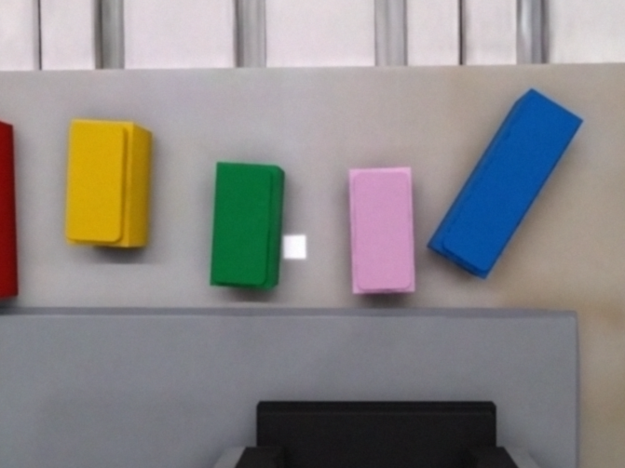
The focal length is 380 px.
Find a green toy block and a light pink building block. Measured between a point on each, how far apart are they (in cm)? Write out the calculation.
Green toy block: at (242, 244), depth ~ 9.5 cm
Light pink building block: at (391, 211), depth ~ 9.5 cm
Offset across the image ~ 3.8 cm
Depth offset = 9.5 - 9.5 = 0.0 cm
Straight-line distance = sqrt(offset across the image**2 + depth offset**2) = sqrt(3.8**2 + 0.0**2) = 3.8 cm
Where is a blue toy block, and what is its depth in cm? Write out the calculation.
Pixel: (499, 167)
Opposite edges: (454, 264), (554, 102)
Size in pixels = sqrt((554 - 454)**2 + (264 - 102)**2) = 190 px
Actual size ~ 4.8 cm
Distance = focal length * actual size / size in pixels = 380 * 4.8 / 190 = 9.6 cm
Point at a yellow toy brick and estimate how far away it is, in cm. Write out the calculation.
Pixel: (120, 185)
Opposite edges: (106, 245), (111, 122)
Size in pixels = sqrt((111 - 106)**2 + (245 - 122)**2) = 123 px
Actual size ~ 3.1 cm
Distance = focal length * actual size / size in pixels = 380 * 3.1 / 123 = 9.6 cm
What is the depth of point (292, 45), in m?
0.106
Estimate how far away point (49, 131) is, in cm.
10.6
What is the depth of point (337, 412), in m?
0.099
